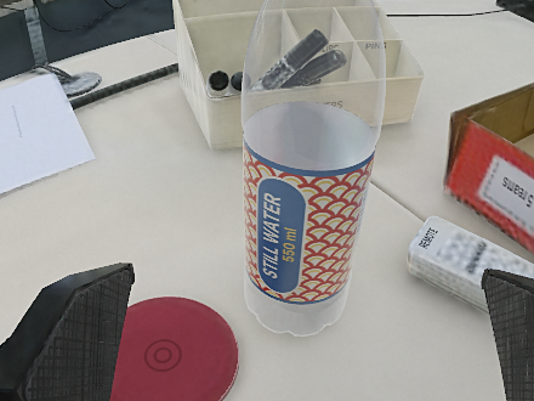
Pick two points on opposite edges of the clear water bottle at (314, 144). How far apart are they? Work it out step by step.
Real span ≈ 5.8 cm
Edges: (243, 138), (374, 150)
Span in the image = √((374 − 243)² + (150 − 138)²) = 132 px
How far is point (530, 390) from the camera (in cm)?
7.9
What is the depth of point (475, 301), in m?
0.295
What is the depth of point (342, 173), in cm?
19.6
